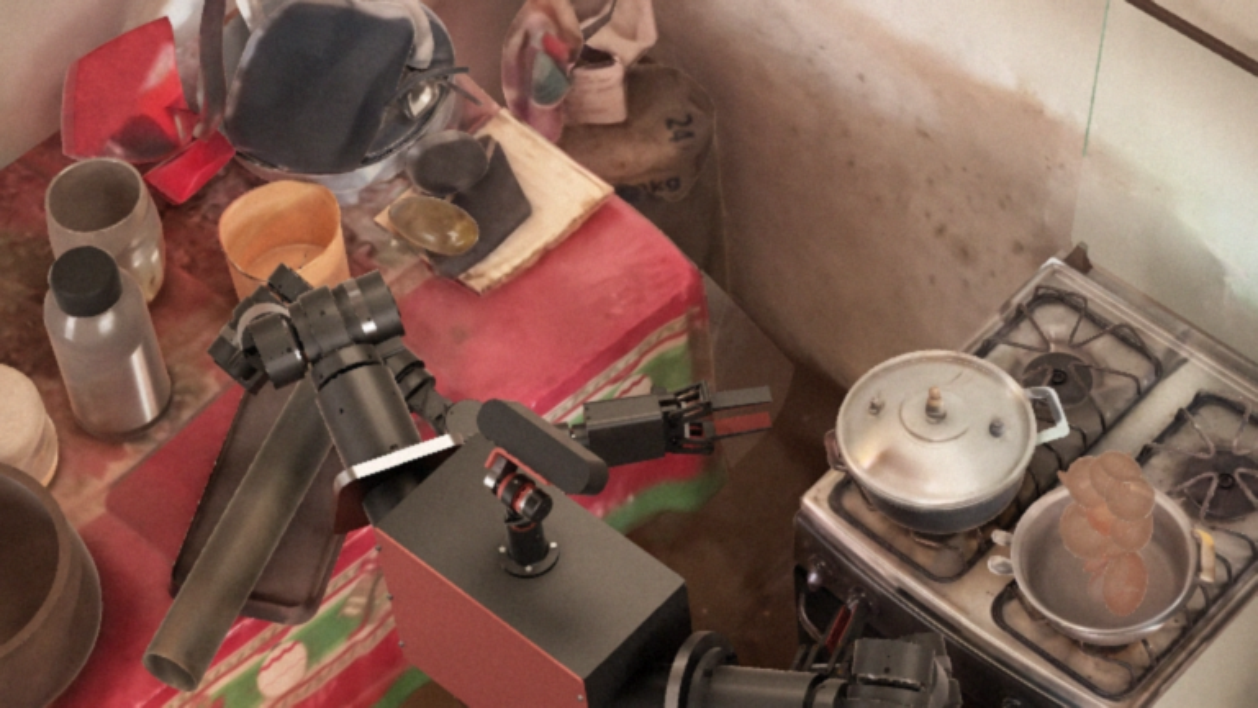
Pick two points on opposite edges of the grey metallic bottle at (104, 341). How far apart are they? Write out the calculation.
Real span ≈ 13.5 cm
Endpoints: (56, 357), (153, 326)
Span in the image = sqrt((153 - 56)^2 + (357 - 326)^2) = 102 px
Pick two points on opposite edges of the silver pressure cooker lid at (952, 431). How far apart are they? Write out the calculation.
Real span ≈ 25.0 cm
Endpoints: (835, 431), (1036, 431)
Span in the image = 1036 - 835 = 201 px
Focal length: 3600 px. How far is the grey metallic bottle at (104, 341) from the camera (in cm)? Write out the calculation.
Distance = focal length * real span / span in the image = 3600 * 13.5 / 102 = 476.5 cm
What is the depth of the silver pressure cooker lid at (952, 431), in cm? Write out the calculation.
Distance = focal length * real span / span in the image = 3600 * 25.0 / 201 = 447.8 cm
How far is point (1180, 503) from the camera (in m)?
4.557
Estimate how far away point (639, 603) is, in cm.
386.0
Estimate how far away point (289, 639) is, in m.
4.744
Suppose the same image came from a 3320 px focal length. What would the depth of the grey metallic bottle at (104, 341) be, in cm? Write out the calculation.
Distance = focal length * real span / span in the image = 3320 * 13.5 / 102 = 439.4 cm
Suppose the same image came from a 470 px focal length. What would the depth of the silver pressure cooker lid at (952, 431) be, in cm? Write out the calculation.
Distance = focal length * real span / span in the image = 470 * 25.0 / 201 = 58.5 cm
